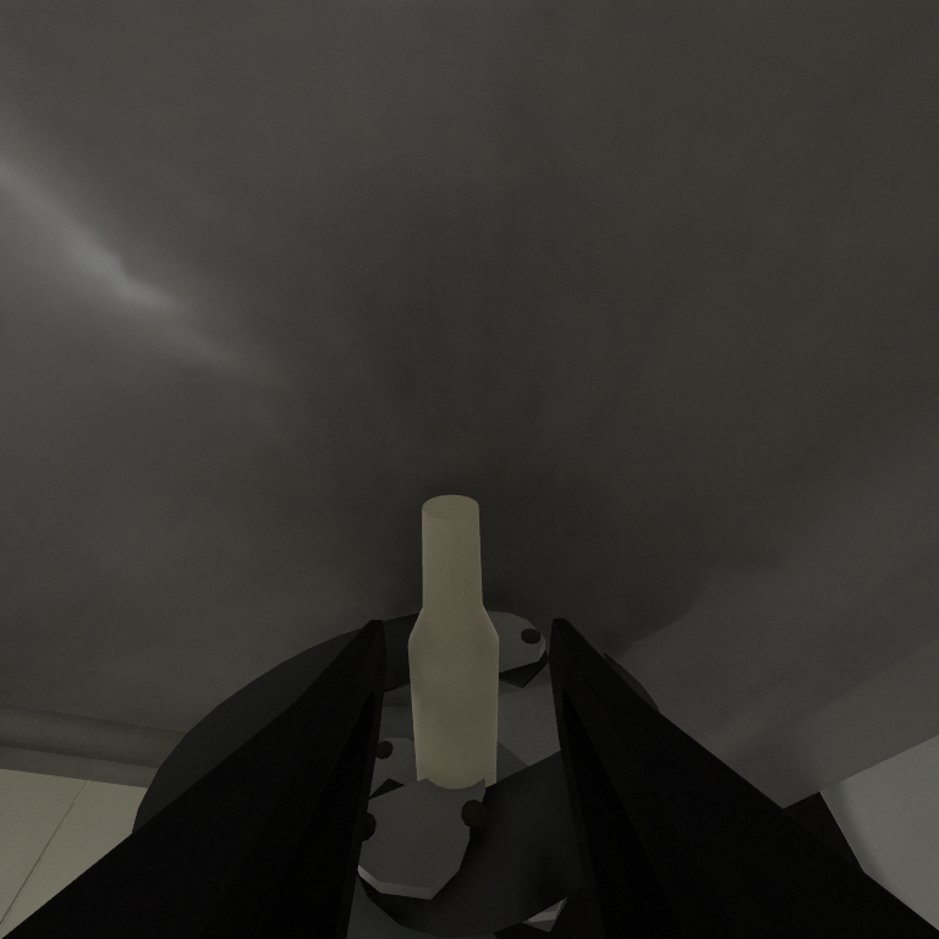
Which way should you move, and how far in each direction, so you point directly at pixel (865, 780)?
[A] 189 millimetres left; 143 millimetres up [B] 189 millimetres right; 143 millimetres up [C] 189 millimetres left; 143 millimetres down [D] 189 millimetres right; 143 millimetres down
[D] 189 millimetres right; 143 millimetres down
Check whether the end effector's approach axis comes within 10 millimetres of pixel (537, 644).
[A] No [B] Yes
[A] No
Please say whether pixel (932, 836) lies to the right of the robot's hand.
[A] No [B] Yes
[B] Yes
If the end effector travels 8 millimetres straight along where it's pointed, does it stop short of pixel (932, 836)?
[A] No [B] Yes
[B] Yes
What advance is still needed to bring the fingertips level with pixel (865, 780)?
[A] 22 millimetres [B] 47 millimetres
[B] 47 millimetres
vertical distance from gripper axis to pixel (932, 836) (gripper frame)?
[A] 136 millimetres down [B] 136 millimetres up
[A] 136 millimetres down
